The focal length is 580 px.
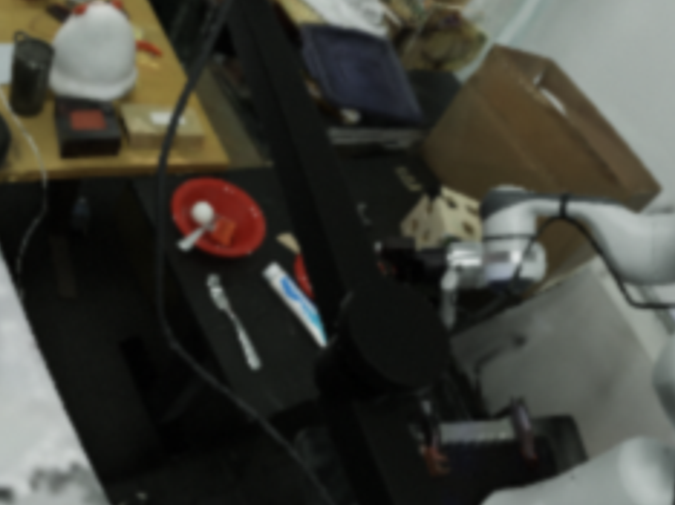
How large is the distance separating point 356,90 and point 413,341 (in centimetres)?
124.5

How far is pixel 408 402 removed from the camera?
2004mm

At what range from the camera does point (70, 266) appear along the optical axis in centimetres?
161.5

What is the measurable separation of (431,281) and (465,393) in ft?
4.126

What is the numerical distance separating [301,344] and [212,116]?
30.06 inches

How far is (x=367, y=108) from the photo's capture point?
1.340 metres

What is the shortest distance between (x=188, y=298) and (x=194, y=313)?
0.028 metres

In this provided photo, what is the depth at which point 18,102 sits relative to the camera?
0.916 m

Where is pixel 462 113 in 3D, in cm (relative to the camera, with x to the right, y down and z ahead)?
(33.6, -35.6, 146.1)

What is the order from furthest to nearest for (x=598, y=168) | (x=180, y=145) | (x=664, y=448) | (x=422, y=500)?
(x=598, y=168) → (x=180, y=145) → (x=664, y=448) → (x=422, y=500)

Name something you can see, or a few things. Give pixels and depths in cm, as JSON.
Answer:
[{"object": "red bowl", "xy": [194, 191], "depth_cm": 103.0}]

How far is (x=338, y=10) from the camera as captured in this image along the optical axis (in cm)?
147.1

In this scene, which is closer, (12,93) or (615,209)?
(615,209)

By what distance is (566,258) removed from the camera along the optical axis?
1.308 meters

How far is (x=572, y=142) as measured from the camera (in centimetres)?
124.4

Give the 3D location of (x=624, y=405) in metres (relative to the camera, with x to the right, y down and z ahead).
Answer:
(0.959, 0.496, 1.704)

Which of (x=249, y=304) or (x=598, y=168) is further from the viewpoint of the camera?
(x=598, y=168)

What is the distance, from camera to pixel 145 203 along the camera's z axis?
3.306ft
